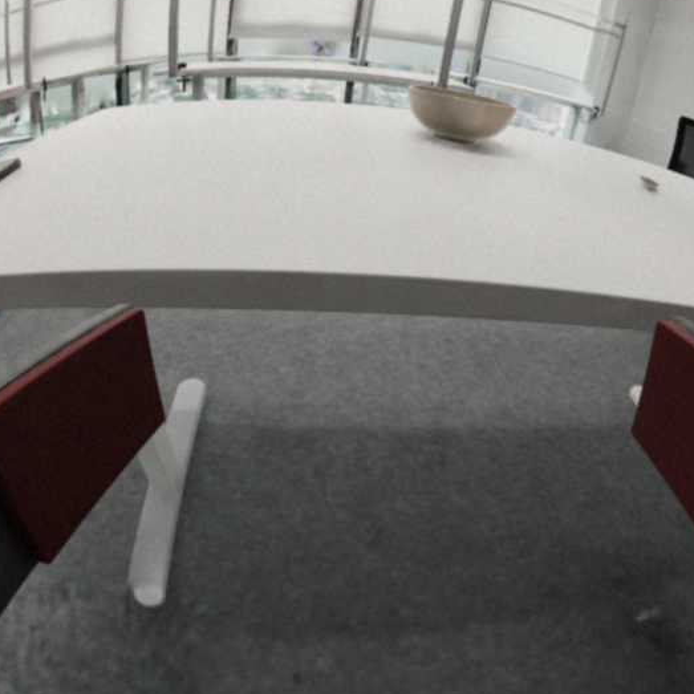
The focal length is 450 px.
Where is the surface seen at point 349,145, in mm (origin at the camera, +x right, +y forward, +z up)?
(-2, 474, 225)

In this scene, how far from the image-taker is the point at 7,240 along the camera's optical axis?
0.25m

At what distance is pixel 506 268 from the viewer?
25.1 centimetres

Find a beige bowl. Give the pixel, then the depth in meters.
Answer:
[471, 125], 0.512 meters

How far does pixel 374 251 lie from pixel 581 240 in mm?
175

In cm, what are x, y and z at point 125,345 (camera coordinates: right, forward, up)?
(-3.9, 7.3, 0.0)

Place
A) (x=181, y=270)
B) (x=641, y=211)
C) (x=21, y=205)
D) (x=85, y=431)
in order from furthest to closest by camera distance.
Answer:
1. (x=641, y=211)
2. (x=21, y=205)
3. (x=181, y=270)
4. (x=85, y=431)

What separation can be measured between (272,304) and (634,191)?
0.54 m

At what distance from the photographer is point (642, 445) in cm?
6.8

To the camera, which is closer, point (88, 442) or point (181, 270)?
point (88, 442)

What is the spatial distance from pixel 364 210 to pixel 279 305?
10.8 cm

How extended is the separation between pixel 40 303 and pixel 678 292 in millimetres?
419

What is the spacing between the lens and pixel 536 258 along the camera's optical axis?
10.60 inches

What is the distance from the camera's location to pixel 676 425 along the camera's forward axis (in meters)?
0.06

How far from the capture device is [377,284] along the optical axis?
23.5cm

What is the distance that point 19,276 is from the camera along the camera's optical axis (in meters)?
0.22

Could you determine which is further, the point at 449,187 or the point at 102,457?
the point at 449,187

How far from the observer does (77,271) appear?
220mm
